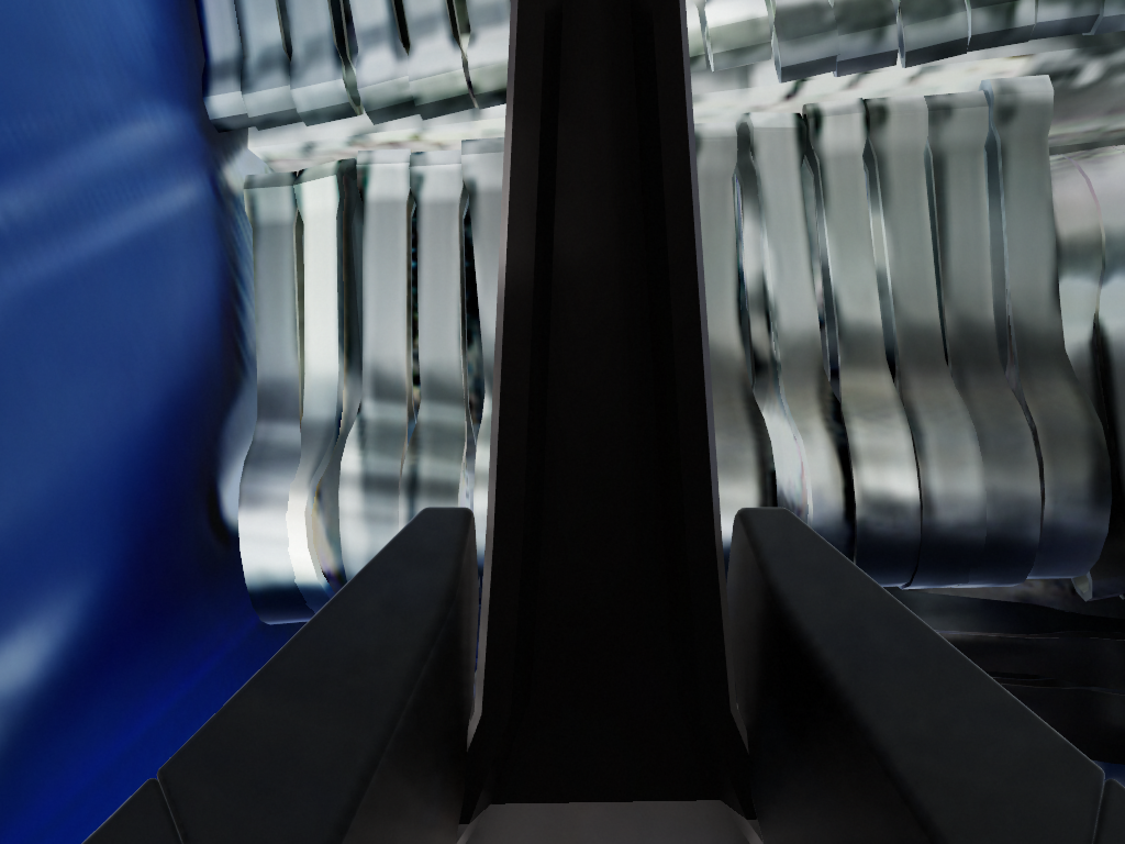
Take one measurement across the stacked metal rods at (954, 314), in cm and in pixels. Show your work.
Real size: about 13.9 cm
Edge pixels: (924, 95), (992, 586)
Size in the image = sqrt((992 - 924)^2 + (586 - 95)^2) = 496 px
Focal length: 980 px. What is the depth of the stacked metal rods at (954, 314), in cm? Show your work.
Depth = focal length * real size / size in the image = 980 * 13.9 / 496 = 27.5 cm
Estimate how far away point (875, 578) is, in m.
0.27
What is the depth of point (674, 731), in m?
0.08
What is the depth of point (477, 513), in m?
0.27
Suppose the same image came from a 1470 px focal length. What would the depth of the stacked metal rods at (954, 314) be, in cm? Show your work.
Depth = focal length * real size / size in the image = 1470 * 13.9 / 496 = 41.2 cm
